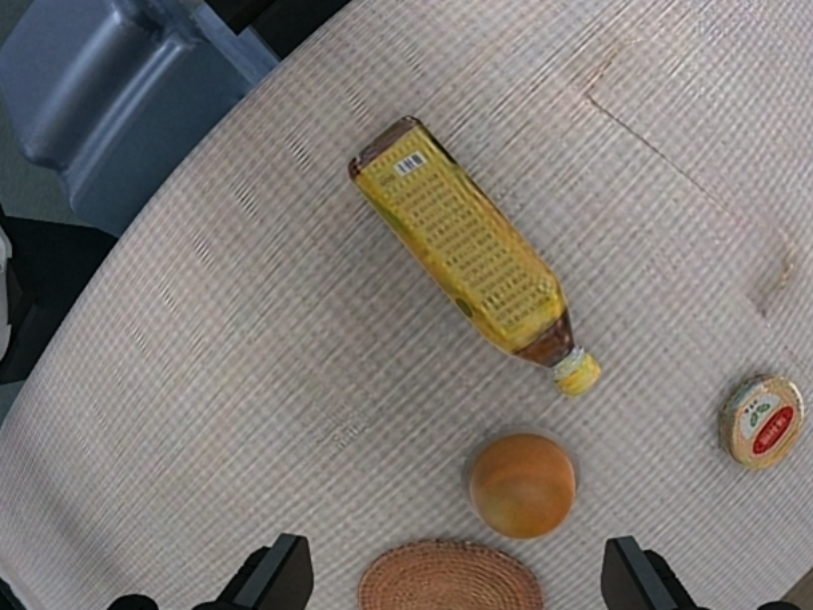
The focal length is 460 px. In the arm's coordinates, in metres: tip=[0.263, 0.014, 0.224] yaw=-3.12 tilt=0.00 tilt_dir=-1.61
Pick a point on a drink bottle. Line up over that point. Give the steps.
Drink bottle: at (415, 190)
Spot straight below the gripper: (462, 388)
Gap right in the picture ≈ -0.026 m
Gap up in the picture ≈ 0.133 m
Picture right, in the arm's axes = (cos(yaw), sin(yaw)) = (cos(-3.12), sin(-3.12)) = (-1.000, -0.022)
Picture up, in the arm's axes = (-sin(yaw), cos(yaw)) = (0.022, -1.000)
Move = gap right × picture right + gap up × picture up = -0.026 × (-1.000, -0.022) + 0.133 × (0.022, -1.000) = (0.029, -0.132) m
Target = tip + move = (0.263, 0.014) + (0.029, -0.132) = (0.292, -0.118) m
Length of the move = √(0.029² + (-0.132)²) = 0.135 m
Lined up before moving (within 0.02 m)? 0.135 ≥ 0.02, so no
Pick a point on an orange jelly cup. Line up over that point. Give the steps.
Orange jelly cup: at (535, 491)
Spot straight below the gripper: (462, 388)
Gap right in the picture ≈ 0.049 m
Gap up in the picture ≈ -0.060 m
Picture right, in the arm's axes = (cos(yaw), sin(yaw)) = (cos(-3.12), sin(-3.12)) = (-1.000, -0.022)
Picture up, in the arm's axes = (-sin(yaw), cos(yaw)) = (0.022, -1.000)
Move = gap right × picture right + gap up × picture up = 0.049 × (-1.000, -0.022) + (-0.060) × (0.022, -1.000) = (-0.050, 0.059) m
Target = tip + move = (0.263, 0.014) + (-0.050, 0.059) = (0.213, 0.073) m
Length of the move = √((-0.050)² + 0.059²) = 0.077 m
Lined up before moving (within 0.02 m)? 0.077 ≥ 0.02, so no
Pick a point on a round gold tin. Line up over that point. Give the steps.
Round gold tin: at (758, 438)
Spot straight below the gripper: (462, 388)
Gap right in the picture ≈ 0.238 m
Gap up in the picture ≈ -0.055 m
Picture right, in the arm's axes = (cos(yaw), sin(yaw)) = (cos(-3.12), sin(-3.12)) = (-1.000, -0.022)
Picture up, in the arm's axes = (-sin(yaw), cos(yaw)) = (0.022, -1.000)
Move = gap right × picture right + gap up × picture up = 0.238 × (-1.000, -0.022) + (-0.055) × (0.022, -1.000) = (-0.239, 0.050) m
Target = tip + move = (0.263, 0.014) + (-0.239, 0.050) = (0.024, 0.064) m
Length of the move = √((-0.239)² + 0.050²) = 0.244 m
Lined up before moving (within 0.02 m)? 0.244 ≥ 0.02, so no
